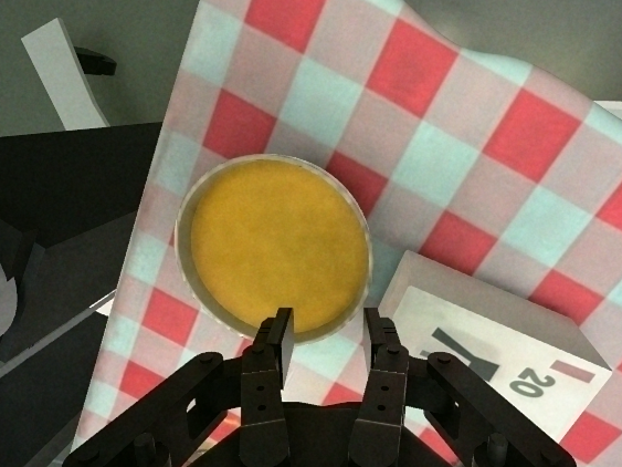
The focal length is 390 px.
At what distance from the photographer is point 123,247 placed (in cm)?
45.4

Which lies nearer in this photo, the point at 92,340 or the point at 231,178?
the point at 231,178

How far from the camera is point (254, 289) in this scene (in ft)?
0.786

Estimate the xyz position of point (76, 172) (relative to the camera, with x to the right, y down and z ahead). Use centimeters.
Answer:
(-24.4, -6.4, 42.6)

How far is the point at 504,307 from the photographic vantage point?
22.3cm

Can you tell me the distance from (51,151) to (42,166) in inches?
1.47

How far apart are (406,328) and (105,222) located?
1.008ft

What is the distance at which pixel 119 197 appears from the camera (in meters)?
0.429

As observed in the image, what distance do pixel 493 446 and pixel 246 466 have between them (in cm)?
6.6

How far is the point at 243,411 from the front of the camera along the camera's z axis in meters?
0.112

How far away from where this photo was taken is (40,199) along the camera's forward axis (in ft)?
1.193

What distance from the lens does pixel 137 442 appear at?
0.358ft

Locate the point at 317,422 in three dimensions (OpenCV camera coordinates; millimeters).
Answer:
(2, 56, 114)

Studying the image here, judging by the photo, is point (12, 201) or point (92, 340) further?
point (92, 340)

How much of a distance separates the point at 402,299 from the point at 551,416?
113 millimetres

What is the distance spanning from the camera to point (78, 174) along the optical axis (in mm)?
425

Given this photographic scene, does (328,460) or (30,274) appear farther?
(30,274)
